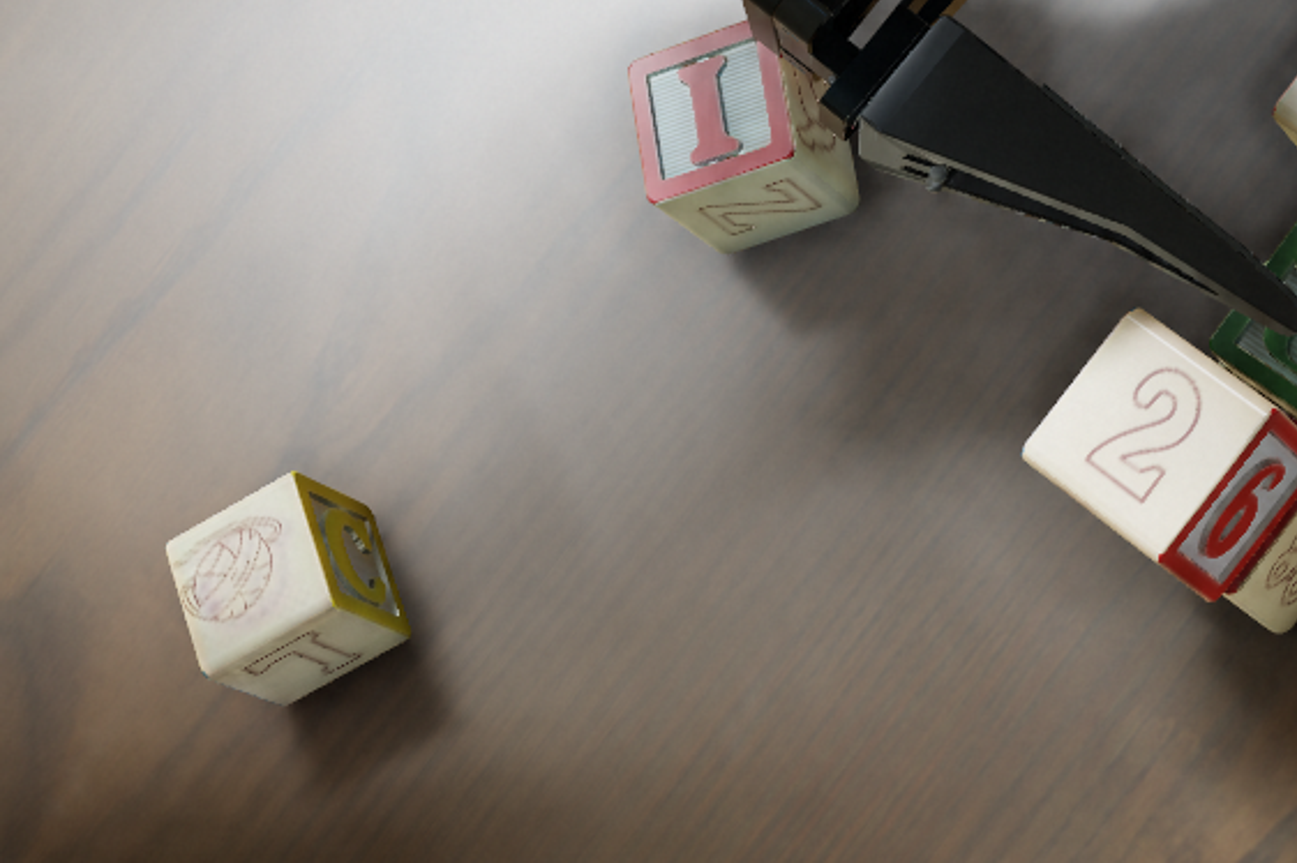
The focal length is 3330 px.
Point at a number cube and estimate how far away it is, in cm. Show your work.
Location: (1215, 453)
Edge pixels: (1078, 377), (1273, 529)
Apparent size = √((1273 - 1078)² + (529 - 377)²) = 247 px
True size ≈ 4.1 cm
Depth = focal length × true size / apparent size = 3330 × 4.1 / 247 = 55.3 cm
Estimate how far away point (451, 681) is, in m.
0.624
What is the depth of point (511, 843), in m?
0.608
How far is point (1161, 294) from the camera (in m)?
0.585
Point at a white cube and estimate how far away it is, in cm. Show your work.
Location: (275, 554)
Edge pixels: (193, 641), (380, 538)
Apparent size = √((380 - 193)² + (641 - 538)²) = 213 px
True size ≈ 4.2 cm
Depth = focal length × true size / apparent size = 3330 × 4.2 / 213 = 65.7 cm
